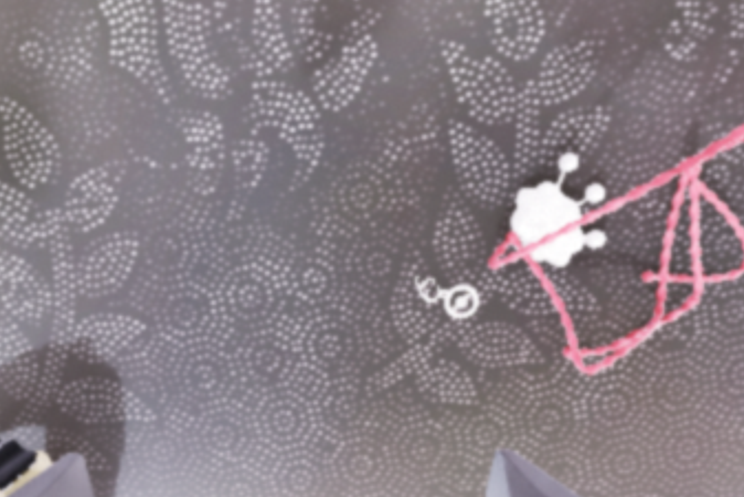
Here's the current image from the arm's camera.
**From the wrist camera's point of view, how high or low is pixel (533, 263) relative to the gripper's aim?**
0.005 m up.

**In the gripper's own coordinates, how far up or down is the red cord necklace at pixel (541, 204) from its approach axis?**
0.023 m up.

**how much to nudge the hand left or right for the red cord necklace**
0.086 m to the right.

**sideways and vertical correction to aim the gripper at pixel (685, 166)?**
0.103 m to the right / 0.045 m up.

